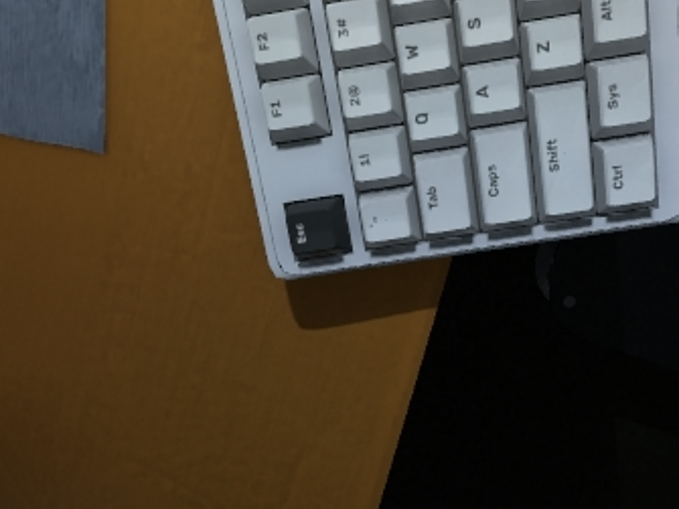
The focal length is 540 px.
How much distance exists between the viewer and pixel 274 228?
0.618 feet

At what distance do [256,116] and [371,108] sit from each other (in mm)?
39

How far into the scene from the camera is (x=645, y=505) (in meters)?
0.940

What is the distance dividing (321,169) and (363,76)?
0.032 m

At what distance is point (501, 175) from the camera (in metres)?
0.168

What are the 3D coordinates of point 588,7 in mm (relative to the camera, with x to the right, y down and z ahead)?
(76, -74, 159)

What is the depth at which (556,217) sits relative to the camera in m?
0.170

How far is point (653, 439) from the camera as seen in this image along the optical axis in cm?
91.7

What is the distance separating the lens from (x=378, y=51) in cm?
17.1

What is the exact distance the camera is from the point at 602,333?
1.784ft

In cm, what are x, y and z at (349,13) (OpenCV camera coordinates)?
(0.5, -7.1, 16.8)

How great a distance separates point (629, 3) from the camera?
155 mm

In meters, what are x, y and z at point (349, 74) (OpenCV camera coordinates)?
(0.005, -0.054, 0.170)

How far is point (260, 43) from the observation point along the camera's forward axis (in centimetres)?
17.3

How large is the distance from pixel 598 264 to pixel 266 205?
0.454 m
